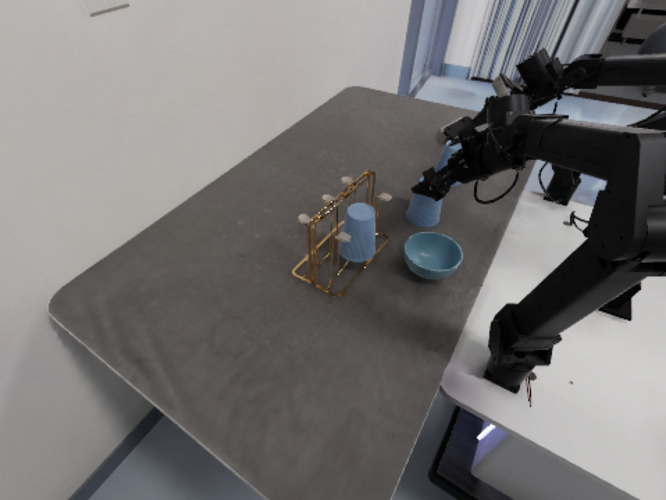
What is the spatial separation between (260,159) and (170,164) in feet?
1.053

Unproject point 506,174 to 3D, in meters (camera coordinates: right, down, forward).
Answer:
(0.498, -0.219, 1.125)

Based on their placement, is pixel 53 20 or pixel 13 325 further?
pixel 13 325

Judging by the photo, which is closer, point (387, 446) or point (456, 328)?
point (387, 446)

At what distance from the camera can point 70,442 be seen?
36.88 inches

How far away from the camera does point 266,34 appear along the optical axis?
1049mm

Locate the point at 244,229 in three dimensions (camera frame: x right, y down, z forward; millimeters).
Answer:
(-237, -50, 915)

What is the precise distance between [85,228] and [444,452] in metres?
1.186

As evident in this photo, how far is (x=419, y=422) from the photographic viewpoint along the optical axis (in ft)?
1.965

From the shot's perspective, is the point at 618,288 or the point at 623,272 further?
the point at 618,288

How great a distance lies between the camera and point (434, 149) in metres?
1.220

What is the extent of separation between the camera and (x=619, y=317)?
758mm

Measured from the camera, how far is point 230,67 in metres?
0.971

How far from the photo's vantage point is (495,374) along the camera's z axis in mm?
633

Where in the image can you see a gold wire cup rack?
(328, 200)

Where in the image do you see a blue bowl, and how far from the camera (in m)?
(433, 256), 0.857 m

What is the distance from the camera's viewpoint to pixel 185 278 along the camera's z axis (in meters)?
0.792

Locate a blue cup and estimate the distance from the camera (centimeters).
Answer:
(362,217), 73.4 centimeters

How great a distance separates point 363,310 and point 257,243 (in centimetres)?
31.4

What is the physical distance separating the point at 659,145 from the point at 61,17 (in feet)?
2.793
